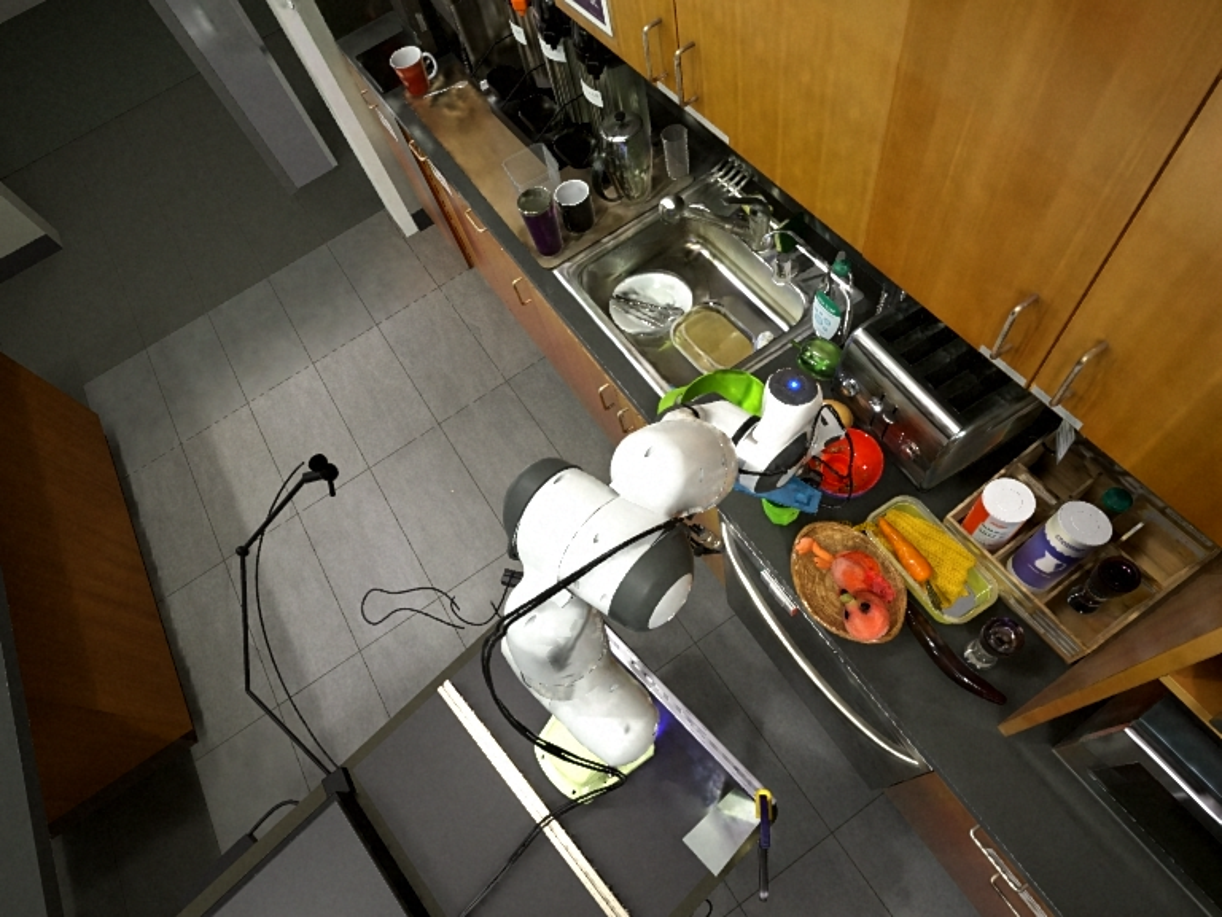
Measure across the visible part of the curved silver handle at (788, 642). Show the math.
Physical size ≈ 59.1 cm
Opposite edges: (722, 562), (902, 780)
Size in pixels = √((902 - 722)² + (780 - 562)²) = 283 px
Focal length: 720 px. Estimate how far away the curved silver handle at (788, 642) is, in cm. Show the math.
Depth = focal length · physical size / size in pixels = 720 · 59.1 / 283 = 150.4 cm
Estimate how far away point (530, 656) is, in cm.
74.0
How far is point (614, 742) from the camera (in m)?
0.906
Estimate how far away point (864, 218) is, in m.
1.023
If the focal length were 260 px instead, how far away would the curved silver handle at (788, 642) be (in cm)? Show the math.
Depth = focal length · physical size / size in pixels = 260 · 59.1 / 283 = 54.3 cm
